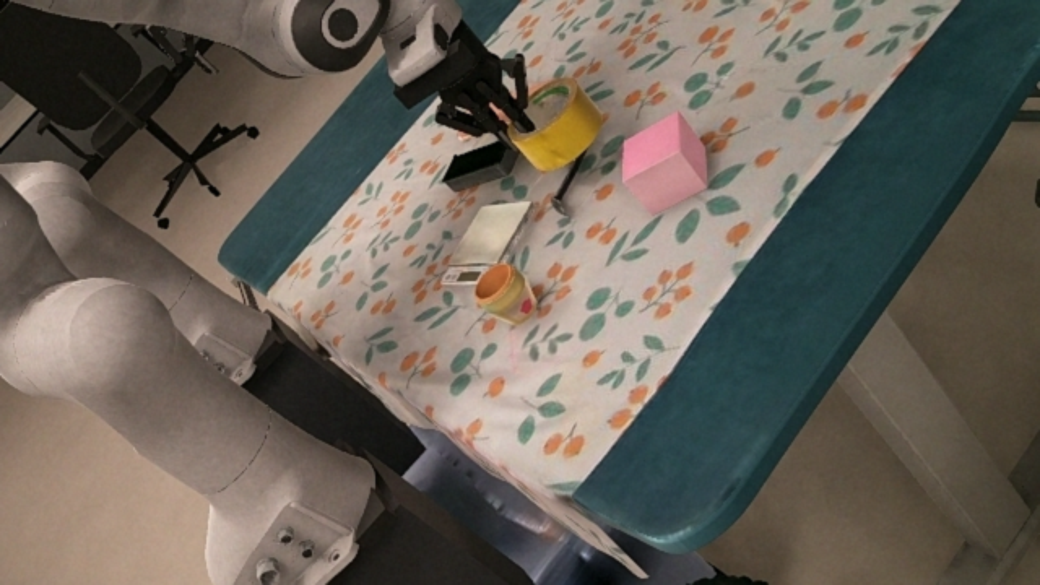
From the look of it, the pink block near (x=668, y=145) is 1.1 m from the camera.
From the lens, the black eraser block near (x=478, y=161) is about 1.4 m away.
Of the small cup and the small silver digital scale, the one in front from the camera's view is the small cup.
